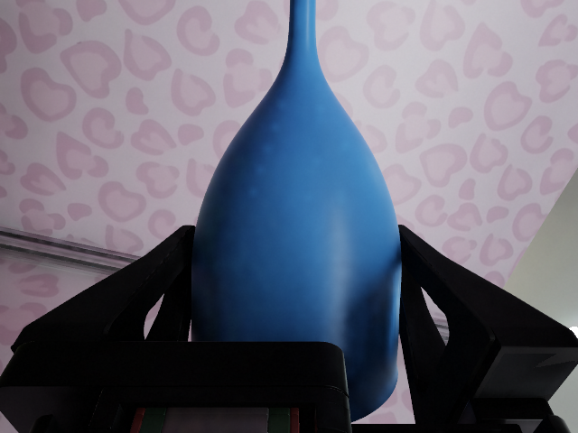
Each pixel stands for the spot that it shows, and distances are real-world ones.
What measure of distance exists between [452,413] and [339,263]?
0.163 feet

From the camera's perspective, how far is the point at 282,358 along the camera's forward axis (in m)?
0.083

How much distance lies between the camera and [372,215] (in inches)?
5.03

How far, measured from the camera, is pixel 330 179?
123 millimetres

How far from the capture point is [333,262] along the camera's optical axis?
0.395ft

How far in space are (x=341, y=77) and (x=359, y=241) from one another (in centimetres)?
50.2

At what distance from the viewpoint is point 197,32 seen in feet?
1.768

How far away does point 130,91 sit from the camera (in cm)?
56.9

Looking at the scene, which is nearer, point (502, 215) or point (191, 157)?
point (191, 157)

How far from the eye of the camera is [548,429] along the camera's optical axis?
75 mm

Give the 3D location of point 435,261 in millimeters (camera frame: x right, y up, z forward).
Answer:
(45, -14, 126)

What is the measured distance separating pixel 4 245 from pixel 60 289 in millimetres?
122

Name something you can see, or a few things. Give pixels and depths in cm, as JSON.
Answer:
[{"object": "blue wine glass", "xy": [272, 278], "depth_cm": 12.0}]

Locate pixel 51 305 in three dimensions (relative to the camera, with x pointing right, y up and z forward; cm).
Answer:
(-34.6, -13.0, 59.9)

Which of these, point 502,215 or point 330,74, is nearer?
point 330,74

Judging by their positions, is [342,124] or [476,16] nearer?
[342,124]

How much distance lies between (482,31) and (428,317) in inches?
21.73

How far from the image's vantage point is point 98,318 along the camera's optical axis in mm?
93
